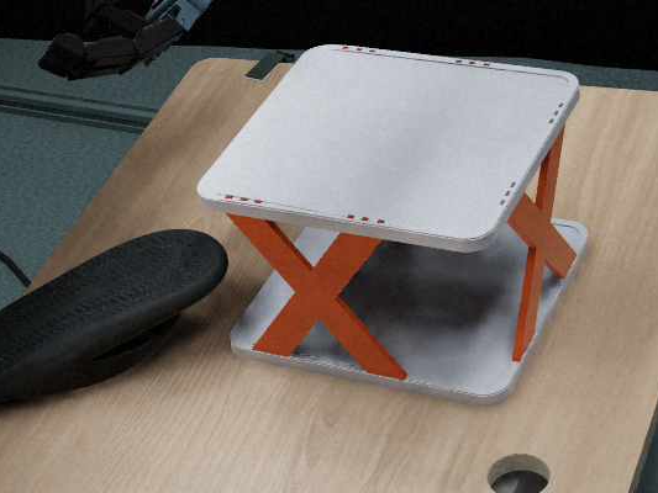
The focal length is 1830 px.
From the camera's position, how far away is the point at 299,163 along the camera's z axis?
4.948ft

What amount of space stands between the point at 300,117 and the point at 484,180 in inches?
7.59

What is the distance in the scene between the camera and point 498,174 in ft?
4.783

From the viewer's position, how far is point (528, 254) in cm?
151.1

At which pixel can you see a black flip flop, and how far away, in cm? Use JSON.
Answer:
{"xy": [59, 332], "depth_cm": 156.5}

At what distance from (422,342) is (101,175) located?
145.5 centimetres

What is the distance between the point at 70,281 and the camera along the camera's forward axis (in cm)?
161.7

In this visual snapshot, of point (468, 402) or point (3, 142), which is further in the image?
point (3, 142)

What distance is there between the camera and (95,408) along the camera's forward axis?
156.2cm

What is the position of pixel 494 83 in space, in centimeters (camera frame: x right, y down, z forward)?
(14.1, -14.0, 156.5)

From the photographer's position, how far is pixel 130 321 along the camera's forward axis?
5.087 feet

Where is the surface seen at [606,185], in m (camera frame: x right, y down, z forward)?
(0.260, -0.057, 1.718)

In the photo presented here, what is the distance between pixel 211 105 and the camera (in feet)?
6.316

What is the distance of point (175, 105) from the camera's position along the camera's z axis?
1935mm

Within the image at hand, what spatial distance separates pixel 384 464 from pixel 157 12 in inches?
18.31

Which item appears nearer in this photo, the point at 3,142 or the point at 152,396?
the point at 152,396

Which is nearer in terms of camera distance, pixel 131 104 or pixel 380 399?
pixel 380 399

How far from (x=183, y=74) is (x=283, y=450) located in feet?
5.676
